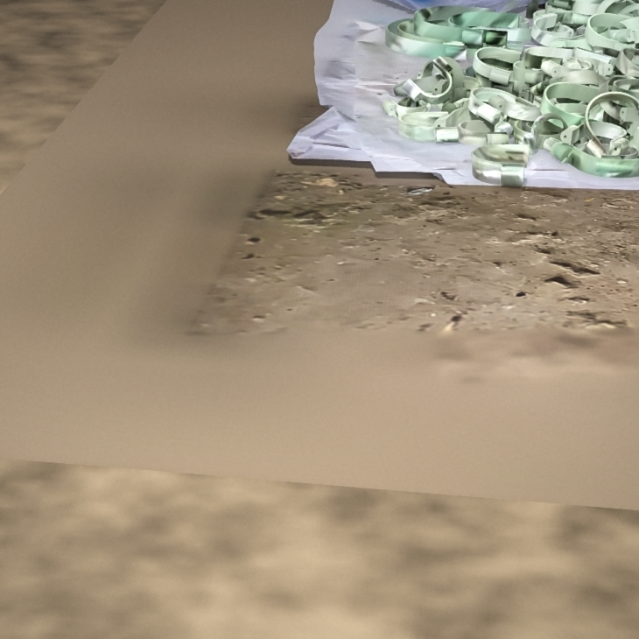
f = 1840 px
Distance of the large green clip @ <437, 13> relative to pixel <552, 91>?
0.56 metres

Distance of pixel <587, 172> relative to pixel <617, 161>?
0.05 metres

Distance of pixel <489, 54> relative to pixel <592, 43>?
0.27 metres

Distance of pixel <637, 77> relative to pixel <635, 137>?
0.29 metres

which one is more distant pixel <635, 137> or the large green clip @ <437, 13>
the large green clip @ <437, 13>

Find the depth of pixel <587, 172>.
2.52 metres

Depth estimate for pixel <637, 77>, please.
2.79 metres

